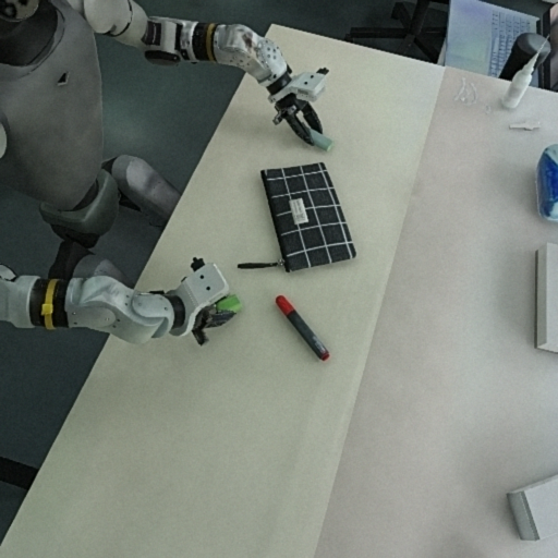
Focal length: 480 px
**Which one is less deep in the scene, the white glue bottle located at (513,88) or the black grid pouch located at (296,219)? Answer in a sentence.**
From the camera's viewpoint, the closer of the white glue bottle located at (513,88) and the black grid pouch located at (296,219) is the black grid pouch.

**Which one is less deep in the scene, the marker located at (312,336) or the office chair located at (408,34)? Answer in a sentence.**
From the camera's viewpoint, the closer of the marker located at (312,336) and the office chair located at (408,34) is the marker.

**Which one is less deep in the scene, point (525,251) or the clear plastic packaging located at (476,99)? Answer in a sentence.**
From the camera's viewpoint, the closer of point (525,251) and the clear plastic packaging located at (476,99) is point (525,251).

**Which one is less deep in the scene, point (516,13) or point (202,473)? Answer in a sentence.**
From the camera's viewpoint, the closer of point (516,13) and point (202,473) is point (202,473).

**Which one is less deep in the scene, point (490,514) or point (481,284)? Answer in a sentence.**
From the camera's viewpoint, the closer of point (490,514) and point (481,284) is point (490,514).

